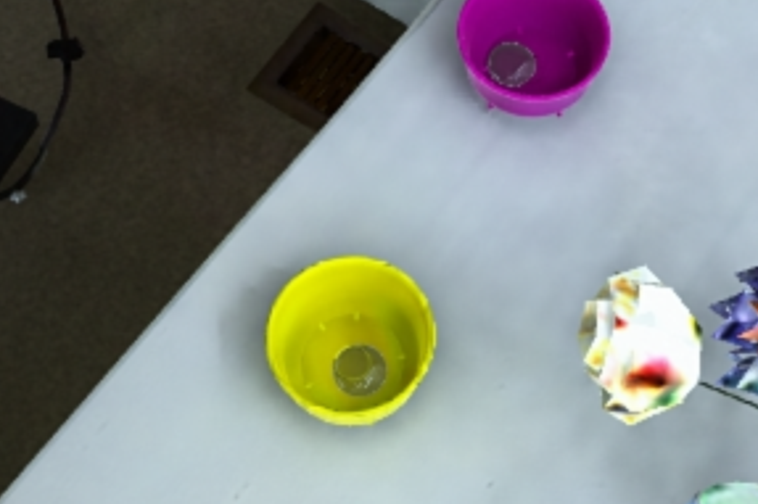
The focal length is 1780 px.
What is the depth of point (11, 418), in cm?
174.2
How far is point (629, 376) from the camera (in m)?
0.51
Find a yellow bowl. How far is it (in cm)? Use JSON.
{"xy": [331, 325], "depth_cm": 66.0}
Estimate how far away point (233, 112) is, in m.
1.92
